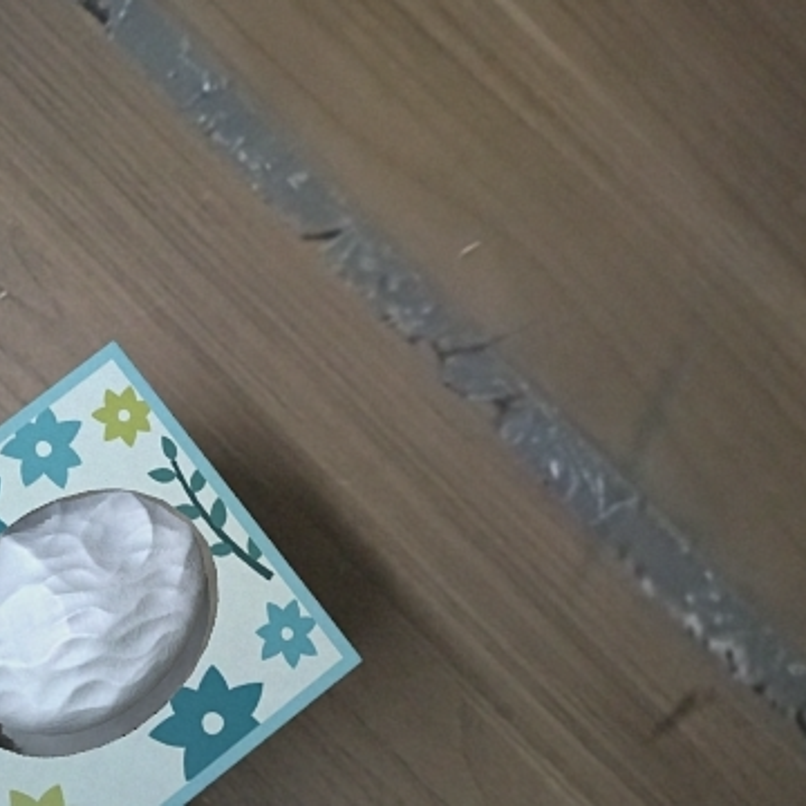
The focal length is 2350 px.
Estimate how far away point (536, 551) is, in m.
0.769
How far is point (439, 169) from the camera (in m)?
0.790
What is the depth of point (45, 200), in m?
0.786
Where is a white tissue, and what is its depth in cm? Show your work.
Pixel: (21, 619)
Opposite edges: (32, 515), (129, 709)
Span in pixels = √((129 - 32)² + (709 - 515)²) = 217 px
Physical span ≈ 6.1 cm
Distance = focal length × physical span / span in pixels = 2350 × 6.1 / 217 = 66.1 cm
